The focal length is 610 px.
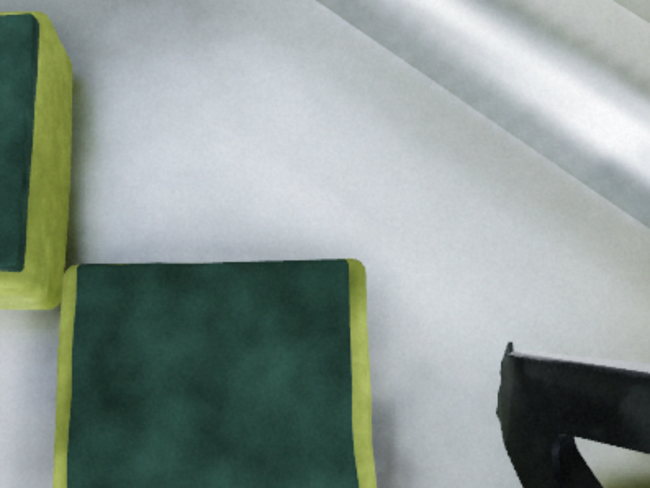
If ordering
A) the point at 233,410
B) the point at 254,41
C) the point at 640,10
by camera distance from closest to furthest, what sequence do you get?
the point at 233,410
the point at 640,10
the point at 254,41

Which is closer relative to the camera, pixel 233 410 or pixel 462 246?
pixel 233 410

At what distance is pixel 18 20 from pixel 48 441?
10.0 cm

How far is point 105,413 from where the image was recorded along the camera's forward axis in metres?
0.115

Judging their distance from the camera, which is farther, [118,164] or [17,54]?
[118,164]

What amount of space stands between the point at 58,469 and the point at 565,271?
13.0 cm

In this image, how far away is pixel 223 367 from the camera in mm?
120

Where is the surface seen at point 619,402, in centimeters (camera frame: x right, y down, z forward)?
(3.4, 1.9, 7.5)

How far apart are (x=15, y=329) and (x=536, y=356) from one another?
122 mm

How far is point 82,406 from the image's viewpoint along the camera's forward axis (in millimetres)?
115

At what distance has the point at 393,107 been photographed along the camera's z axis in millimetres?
172

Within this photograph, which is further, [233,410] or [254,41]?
[254,41]

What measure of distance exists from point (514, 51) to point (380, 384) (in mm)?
96

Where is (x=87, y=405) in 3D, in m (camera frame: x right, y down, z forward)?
(-0.047, 0.032, 0.115)

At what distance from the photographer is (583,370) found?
8.2 cm

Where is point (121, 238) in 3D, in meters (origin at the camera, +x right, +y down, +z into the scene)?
(-0.054, -0.002, 0.156)

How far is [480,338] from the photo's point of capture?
0.521 feet

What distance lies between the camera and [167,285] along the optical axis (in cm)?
12.3

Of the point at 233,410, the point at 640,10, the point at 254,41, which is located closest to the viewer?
the point at 233,410

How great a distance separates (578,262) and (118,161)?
124 mm

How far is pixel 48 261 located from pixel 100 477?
0.052m

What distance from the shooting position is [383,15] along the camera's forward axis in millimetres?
177

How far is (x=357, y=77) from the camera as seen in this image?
173 mm
